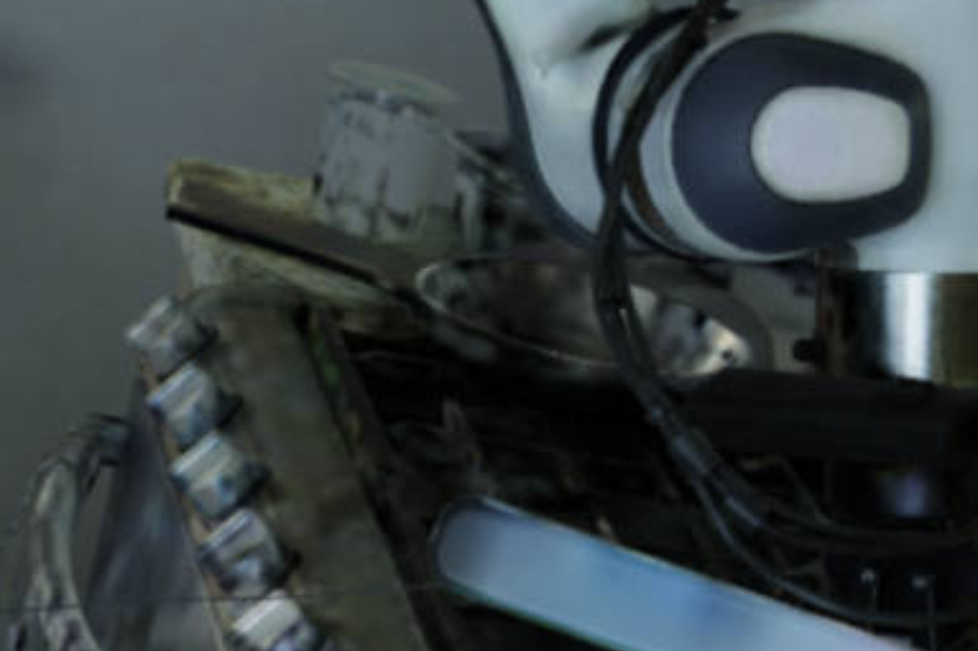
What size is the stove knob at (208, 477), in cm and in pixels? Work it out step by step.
Real size ≈ 4.0 cm
Edge pixels: (186, 497), (239, 451)
Size in pixels = √((239 - 186)² + (497 - 451)²) = 70 px
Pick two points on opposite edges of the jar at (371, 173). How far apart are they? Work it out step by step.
Real size ≈ 12.3 cm
Edge pixels: (356, 234), (398, 69)
Size in pixels = √((398 - 356)² + (234 - 69)²) = 170 px
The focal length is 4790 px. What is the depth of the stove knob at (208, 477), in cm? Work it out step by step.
Depth = focal length · real size / size in pixels = 4790 · 4.0 / 70 = 273.7 cm
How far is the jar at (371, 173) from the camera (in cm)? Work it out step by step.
Depth = focal length · real size / size in pixels = 4790 · 12.3 / 170 = 346.6 cm
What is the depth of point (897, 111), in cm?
189.7
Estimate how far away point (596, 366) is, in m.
2.826
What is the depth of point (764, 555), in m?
2.718
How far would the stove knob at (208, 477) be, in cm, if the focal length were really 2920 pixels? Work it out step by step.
Depth = focal length · real size / size in pixels = 2920 · 4.0 / 70 = 166.9 cm
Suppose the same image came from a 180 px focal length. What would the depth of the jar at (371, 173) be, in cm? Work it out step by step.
Depth = focal length · real size / size in pixels = 180 · 12.3 / 170 = 13.0 cm
